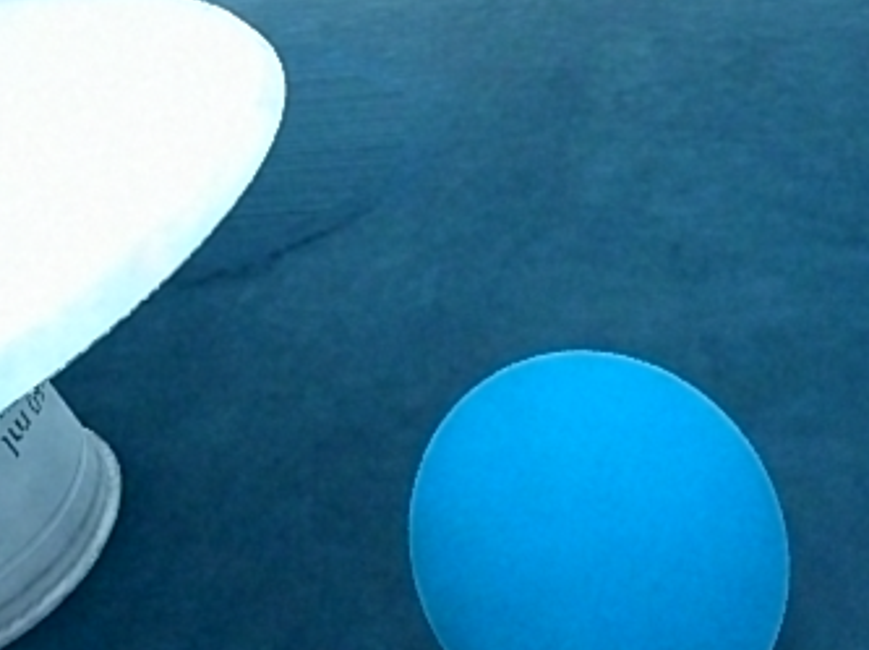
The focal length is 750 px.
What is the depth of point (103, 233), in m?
0.105
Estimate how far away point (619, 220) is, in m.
0.264
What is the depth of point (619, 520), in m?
0.104
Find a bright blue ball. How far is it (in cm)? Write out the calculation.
Position in the image: (609, 528)
Edge pixels: (409, 549), (788, 549)
Apparent size = 788 - 409 = 379 px
True size: about 5.7 cm
Depth = focal length * true size / apparent size = 750 * 5.7 / 379 = 11.3 cm
